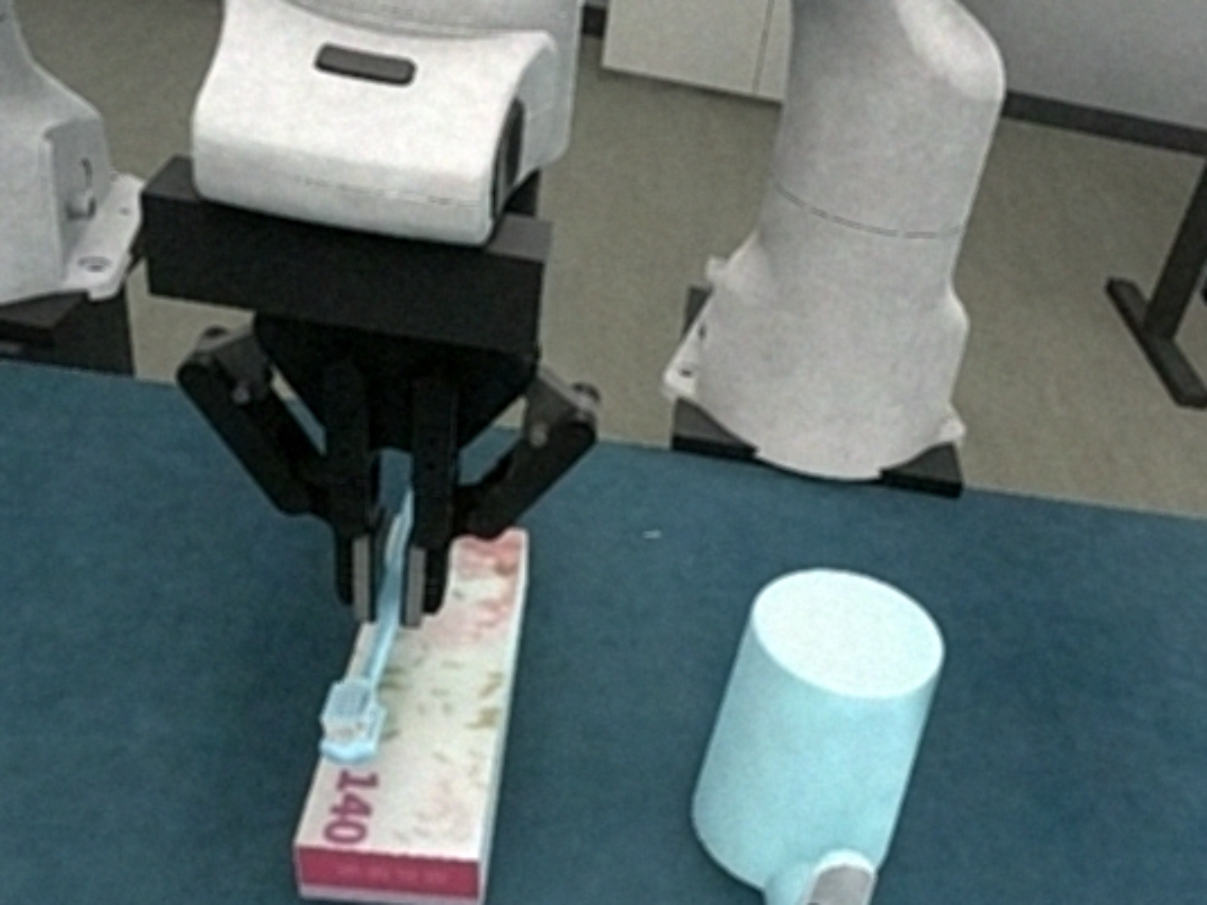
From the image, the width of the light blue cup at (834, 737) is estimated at 3 inches.
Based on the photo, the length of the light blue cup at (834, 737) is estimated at 5 inches.
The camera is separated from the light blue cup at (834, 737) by 17 inches.
